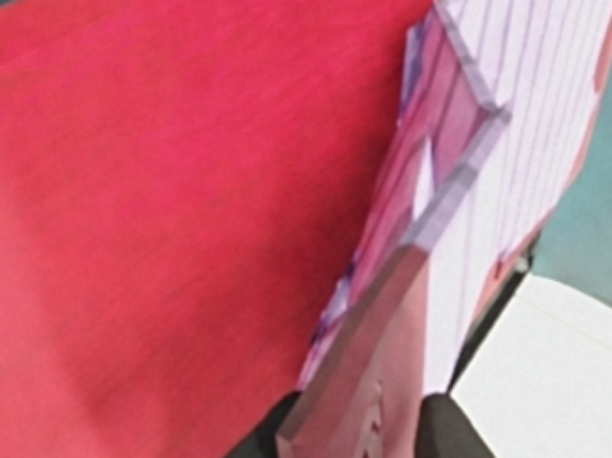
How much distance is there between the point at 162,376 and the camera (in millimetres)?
195

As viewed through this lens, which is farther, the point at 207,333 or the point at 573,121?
the point at 573,121

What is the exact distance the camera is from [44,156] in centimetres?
12.7

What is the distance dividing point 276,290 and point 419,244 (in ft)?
0.51

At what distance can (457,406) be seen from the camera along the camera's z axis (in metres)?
0.07

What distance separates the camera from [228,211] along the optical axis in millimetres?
179

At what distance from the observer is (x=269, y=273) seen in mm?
212

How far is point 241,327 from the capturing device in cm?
21.5

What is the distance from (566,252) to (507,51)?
676 mm

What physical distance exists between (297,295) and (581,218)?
0.68m

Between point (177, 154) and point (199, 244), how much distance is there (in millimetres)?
33

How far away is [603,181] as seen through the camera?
72.5cm

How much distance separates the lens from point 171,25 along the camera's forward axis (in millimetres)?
131

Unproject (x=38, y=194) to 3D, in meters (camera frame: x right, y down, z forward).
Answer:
(-0.052, -0.008, 0.130)

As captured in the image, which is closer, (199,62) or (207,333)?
(199,62)

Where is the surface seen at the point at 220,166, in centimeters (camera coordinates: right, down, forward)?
(-2.2, -1.8, 16.6)
